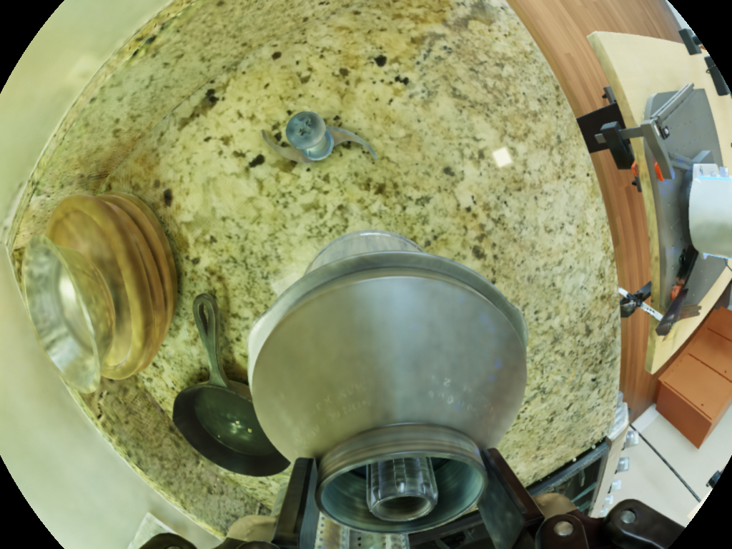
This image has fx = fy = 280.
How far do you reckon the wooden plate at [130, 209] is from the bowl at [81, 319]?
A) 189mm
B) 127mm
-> B
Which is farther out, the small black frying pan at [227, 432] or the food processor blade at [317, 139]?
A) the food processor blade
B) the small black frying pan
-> B
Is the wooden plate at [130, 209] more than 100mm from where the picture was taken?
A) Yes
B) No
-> A
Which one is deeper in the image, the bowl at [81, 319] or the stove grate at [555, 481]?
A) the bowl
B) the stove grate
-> B
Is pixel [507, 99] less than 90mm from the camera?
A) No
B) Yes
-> A
